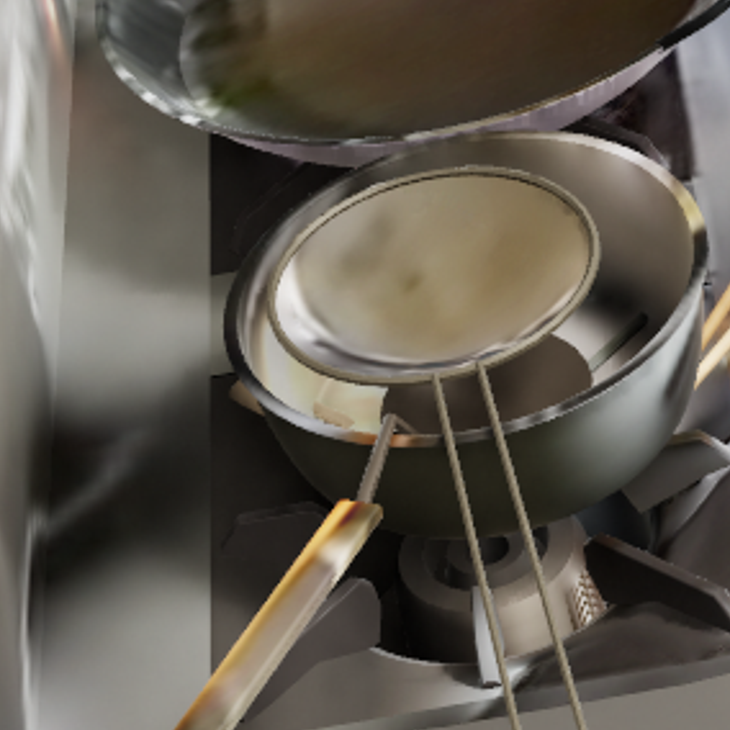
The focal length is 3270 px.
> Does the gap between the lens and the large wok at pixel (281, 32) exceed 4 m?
Nope.
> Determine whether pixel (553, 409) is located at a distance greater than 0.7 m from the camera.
Yep.
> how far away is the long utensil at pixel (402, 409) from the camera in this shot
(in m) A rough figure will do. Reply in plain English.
I'd say 1.8 m.
